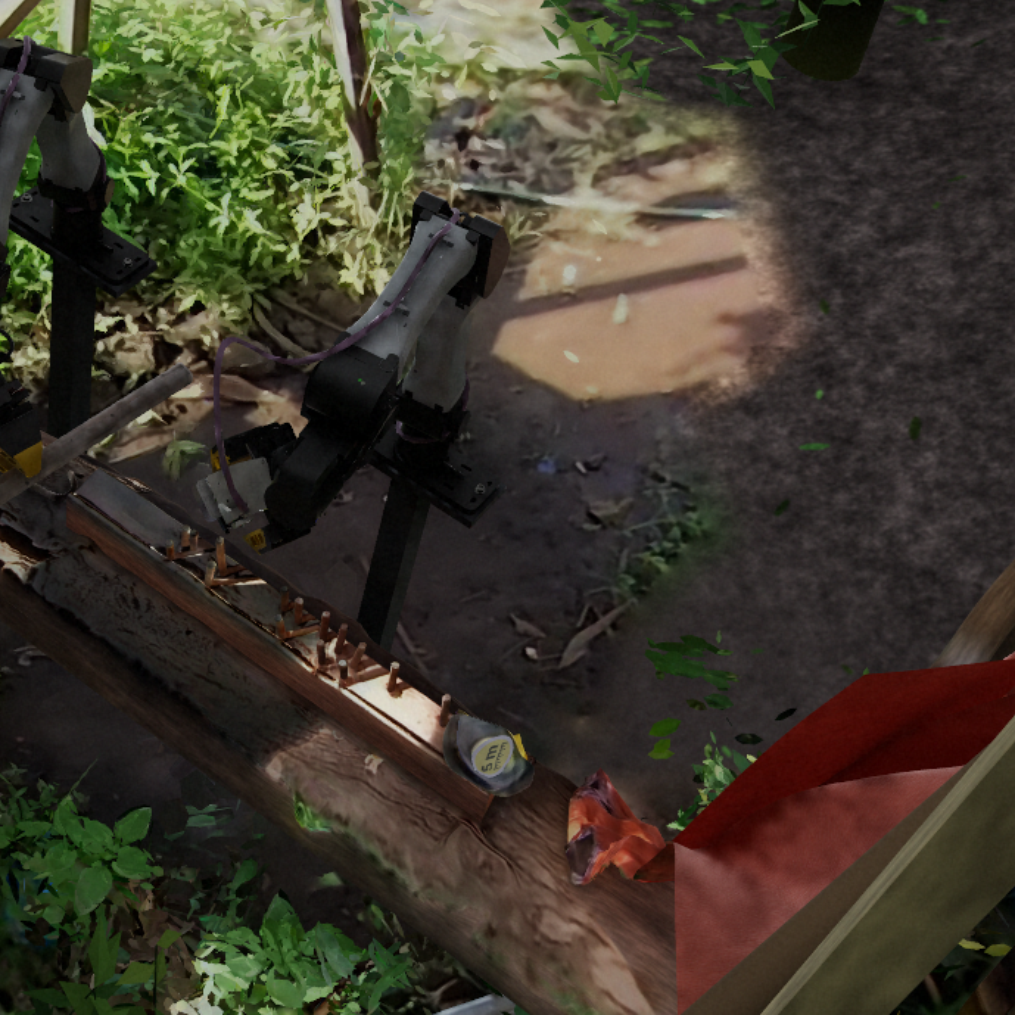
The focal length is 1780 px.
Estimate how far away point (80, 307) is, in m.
2.406
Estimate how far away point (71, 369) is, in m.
2.483
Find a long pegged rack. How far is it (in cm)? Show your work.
Pixel: (214, 591)
Endpoints: (266, 670), (307, 611)
Apparent size = √((307 - 266)² + (670 - 611)²) = 72 px
Actual size ≈ 7.9 cm
Distance from the camera = focal length × actual size / apparent size = 1780 × 7.9 / 72 = 195.3 cm
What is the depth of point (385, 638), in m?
2.432
